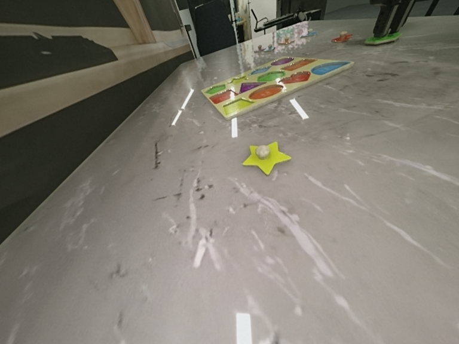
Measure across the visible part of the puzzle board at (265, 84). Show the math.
Real size ≈ 22.5 cm
Opposite edges: (213, 106), (326, 59)
Apparent size = √((326 - 213)² + (106 - 59)²) = 122 px
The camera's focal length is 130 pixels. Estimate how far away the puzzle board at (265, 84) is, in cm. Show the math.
Depth = focal length · real size / apparent size = 130 · 22.5 / 122 = 24.0 cm
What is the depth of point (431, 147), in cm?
9.8
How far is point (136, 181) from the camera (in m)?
0.158
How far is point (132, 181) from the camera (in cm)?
15.9
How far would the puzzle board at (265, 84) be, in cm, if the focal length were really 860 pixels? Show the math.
Depth = focal length · real size / apparent size = 860 · 22.5 / 122 = 158.6 cm
